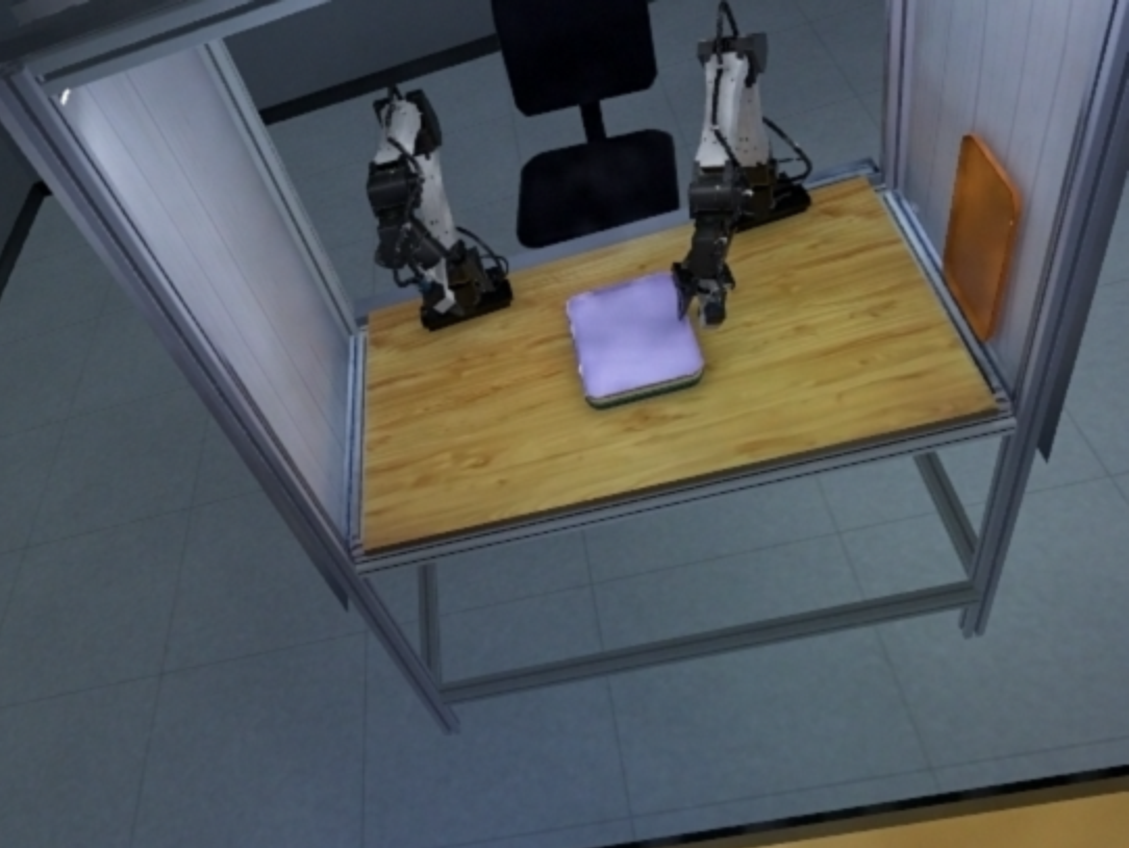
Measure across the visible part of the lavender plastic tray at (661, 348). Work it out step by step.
Actual size ~ 21.6 cm
Edges: (574, 350), (689, 320)
Apparent size = sqrt((689 - 574)**2 + (350 - 320)**2) = 119 px
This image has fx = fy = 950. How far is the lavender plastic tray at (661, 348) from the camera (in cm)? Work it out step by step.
Depth = focal length * actual size / apparent size = 950 * 21.6 / 119 = 172.4 cm
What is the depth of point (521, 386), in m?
1.83
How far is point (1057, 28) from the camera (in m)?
1.22
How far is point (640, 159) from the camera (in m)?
2.67
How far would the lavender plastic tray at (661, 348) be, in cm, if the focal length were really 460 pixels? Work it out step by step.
Depth = focal length * actual size / apparent size = 460 * 21.6 / 119 = 83.5 cm
